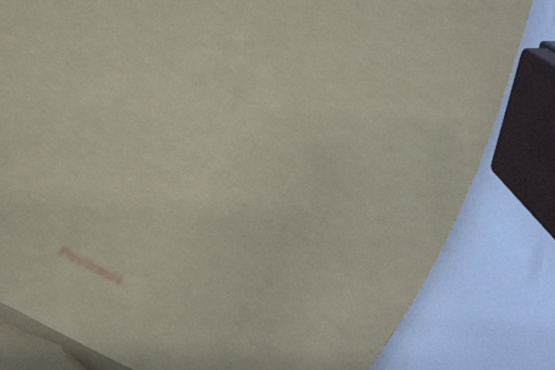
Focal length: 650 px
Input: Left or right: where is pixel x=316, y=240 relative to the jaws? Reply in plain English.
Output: Right, I think.
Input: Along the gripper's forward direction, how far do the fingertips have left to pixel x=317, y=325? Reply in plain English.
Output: Pixel x=317, y=325: 1.3 centimetres.
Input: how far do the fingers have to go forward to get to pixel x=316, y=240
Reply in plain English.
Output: I'd say 2.6 centimetres.
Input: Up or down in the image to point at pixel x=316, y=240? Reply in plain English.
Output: That's a move down.
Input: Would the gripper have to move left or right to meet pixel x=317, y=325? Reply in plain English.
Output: Right, that's it.
